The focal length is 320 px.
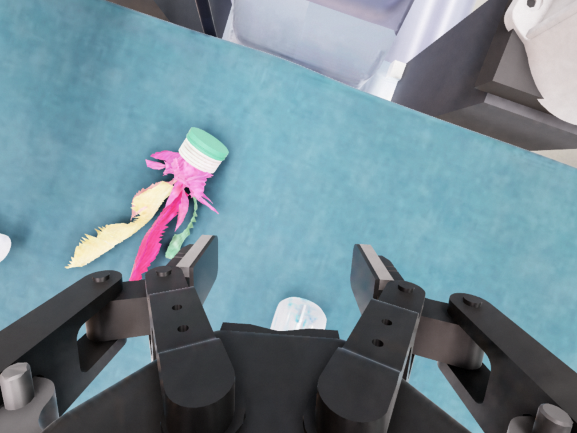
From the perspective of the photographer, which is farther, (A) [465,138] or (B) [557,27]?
(A) [465,138]

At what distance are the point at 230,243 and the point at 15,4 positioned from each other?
31.5cm

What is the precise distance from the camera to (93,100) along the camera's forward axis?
0.30m

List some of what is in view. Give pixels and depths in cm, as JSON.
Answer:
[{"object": "colourful feathery toy", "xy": [190, 167], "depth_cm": 28.6}]

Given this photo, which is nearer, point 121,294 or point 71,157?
point 121,294

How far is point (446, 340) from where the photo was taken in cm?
10.1

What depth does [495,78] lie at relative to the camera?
0.29 meters

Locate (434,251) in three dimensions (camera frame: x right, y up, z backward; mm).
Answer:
(153, -36, -343)

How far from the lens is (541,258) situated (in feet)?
1.14

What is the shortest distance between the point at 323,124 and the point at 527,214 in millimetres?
232

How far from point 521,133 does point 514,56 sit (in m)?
0.12

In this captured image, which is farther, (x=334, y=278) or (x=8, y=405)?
(x=334, y=278)

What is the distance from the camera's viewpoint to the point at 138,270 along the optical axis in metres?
0.30

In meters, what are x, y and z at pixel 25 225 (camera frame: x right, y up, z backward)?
(-0.278, -0.010, -0.324)

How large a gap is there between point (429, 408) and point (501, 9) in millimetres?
431

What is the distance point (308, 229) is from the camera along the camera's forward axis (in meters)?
0.33

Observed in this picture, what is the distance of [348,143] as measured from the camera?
321 millimetres

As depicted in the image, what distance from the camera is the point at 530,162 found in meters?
0.33
